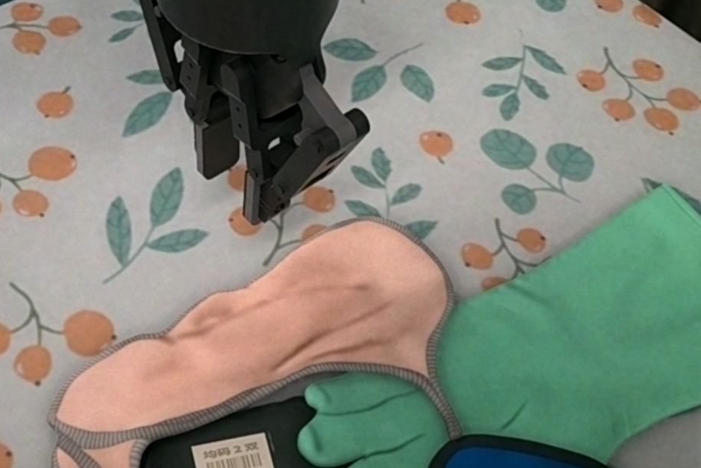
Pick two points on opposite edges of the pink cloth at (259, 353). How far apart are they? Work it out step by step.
Physical size ~ 19.8 cm
Endpoints: (59, 389), (446, 321)
Apparent size = sqrt((446 - 59)**2 + (389 - 321)**2) = 393 px
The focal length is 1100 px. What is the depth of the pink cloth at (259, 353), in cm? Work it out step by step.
Distance = focal length * physical size / apparent size = 1100 * 19.8 / 393 = 55.4 cm
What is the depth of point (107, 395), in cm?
53.8
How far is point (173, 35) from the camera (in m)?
0.505
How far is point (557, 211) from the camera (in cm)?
63.7
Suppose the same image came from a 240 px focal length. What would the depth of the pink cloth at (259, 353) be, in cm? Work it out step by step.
Distance = focal length * physical size / apparent size = 240 * 19.8 / 393 = 12.1 cm
